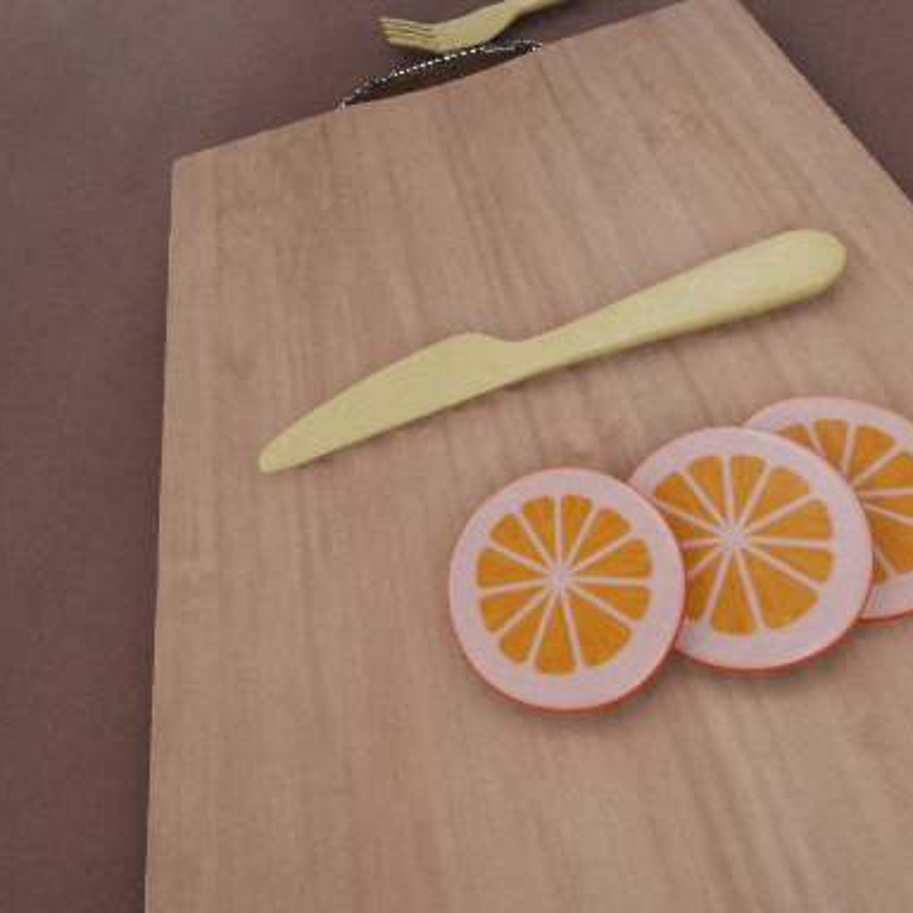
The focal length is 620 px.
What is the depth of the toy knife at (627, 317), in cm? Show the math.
Physical size ≈ 16.5 cm
Edge pixels: (280, 432), (843, 247)
Apparent size = √((843 − 280)² + (432 − 247)²) = 593 px
Distance from the camera = focal length × physical size / apparent size = 620 × 16.5 / 593 = 17.3 cm
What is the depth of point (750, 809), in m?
0.122
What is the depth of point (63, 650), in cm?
18.3
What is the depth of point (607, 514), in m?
0.145
